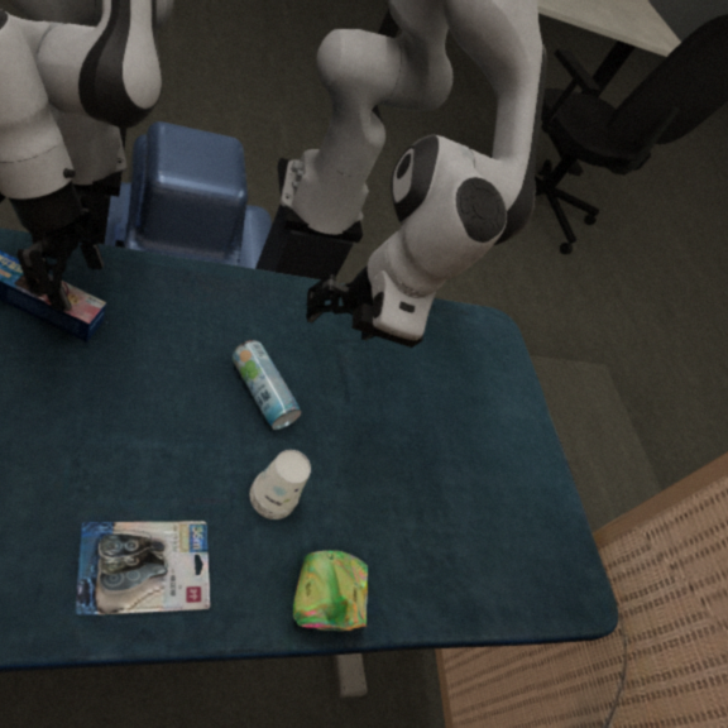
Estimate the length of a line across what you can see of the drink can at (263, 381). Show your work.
Physical span ≈ 15.4 cm
Edge pixels: (241, 344), (289, 424)
Apparent span = √((289 − 241)² + (424 − 344)²) = 93 px
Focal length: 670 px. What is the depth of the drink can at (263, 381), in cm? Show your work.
Depth = focal length × physical span ÷ apparent span = 670 × 15.4 ÷ 93 = 110.9 cm
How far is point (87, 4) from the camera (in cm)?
98.7
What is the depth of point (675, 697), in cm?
103.4
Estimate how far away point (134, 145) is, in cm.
146.8
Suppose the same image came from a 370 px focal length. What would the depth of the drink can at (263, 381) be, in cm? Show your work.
Depth = focal length × physical span ÷ apparent span = 370 × 15.4 ÷ 93 = 61.3 cm
